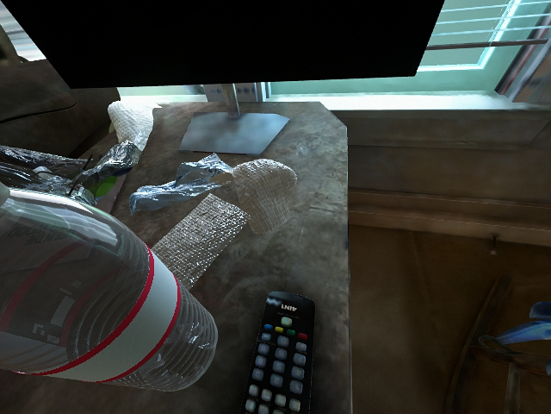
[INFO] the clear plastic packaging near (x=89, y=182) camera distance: 0.250 meters
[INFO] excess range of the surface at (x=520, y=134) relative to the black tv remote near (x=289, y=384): 0.438 meters
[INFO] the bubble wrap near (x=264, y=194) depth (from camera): 0.261 meters
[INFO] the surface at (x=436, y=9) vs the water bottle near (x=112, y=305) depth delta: 0.182 meters
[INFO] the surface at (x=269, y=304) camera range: 0.196 meters
